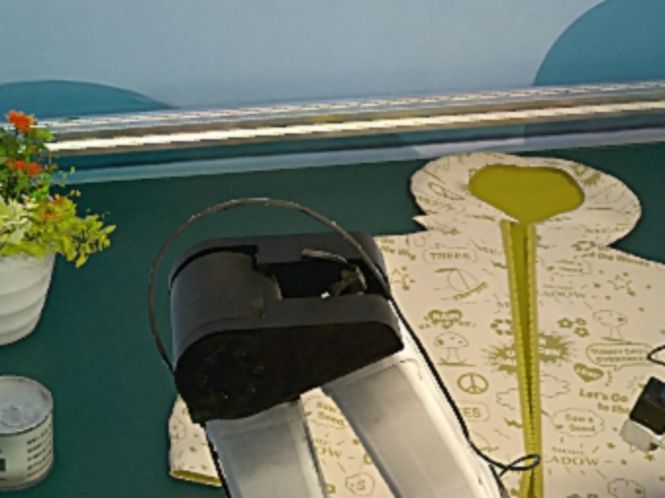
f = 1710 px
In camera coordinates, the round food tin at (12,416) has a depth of 1.39 m.
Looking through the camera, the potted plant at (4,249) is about 1.46 m away.
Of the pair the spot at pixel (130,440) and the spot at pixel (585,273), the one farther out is the spot at pixel (585,273).
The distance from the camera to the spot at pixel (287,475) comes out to 1.01 m.
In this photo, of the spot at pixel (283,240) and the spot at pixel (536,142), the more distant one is the spot at pixel (536,142).
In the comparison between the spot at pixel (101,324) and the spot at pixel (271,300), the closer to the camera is the spot at pixel (271,300).
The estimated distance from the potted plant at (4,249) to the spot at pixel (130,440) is 0.19 m.
